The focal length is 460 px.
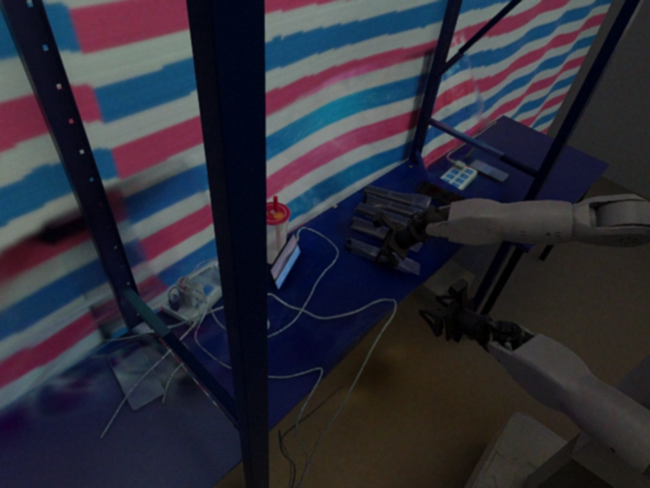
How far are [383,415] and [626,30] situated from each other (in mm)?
1473

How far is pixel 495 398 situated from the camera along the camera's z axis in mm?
1901

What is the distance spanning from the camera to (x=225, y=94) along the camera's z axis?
0.329m

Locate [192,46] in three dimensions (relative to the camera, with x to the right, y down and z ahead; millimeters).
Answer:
(-93, -138, 320)

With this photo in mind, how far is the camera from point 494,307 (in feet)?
7.344

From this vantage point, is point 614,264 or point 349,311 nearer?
point 349,311

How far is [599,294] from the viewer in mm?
2359

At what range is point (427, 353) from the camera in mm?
2025

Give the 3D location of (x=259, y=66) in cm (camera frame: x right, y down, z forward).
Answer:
(-4.8, -13.1, 33.8)

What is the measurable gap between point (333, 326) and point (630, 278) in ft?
6.764

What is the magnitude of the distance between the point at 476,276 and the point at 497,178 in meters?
0.652

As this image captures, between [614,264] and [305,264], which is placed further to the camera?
[614,264]

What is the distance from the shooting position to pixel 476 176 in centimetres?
191.1

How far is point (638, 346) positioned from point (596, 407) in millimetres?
1673

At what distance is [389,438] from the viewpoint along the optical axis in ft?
5.734

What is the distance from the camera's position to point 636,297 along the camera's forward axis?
2365 mm

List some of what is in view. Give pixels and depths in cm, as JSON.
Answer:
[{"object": "grey flat slab", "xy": [499, 176], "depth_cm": 191.1}, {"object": "clear plastic sleeve", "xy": [369, 250], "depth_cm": 135.7}]

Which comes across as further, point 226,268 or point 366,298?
point 366,298
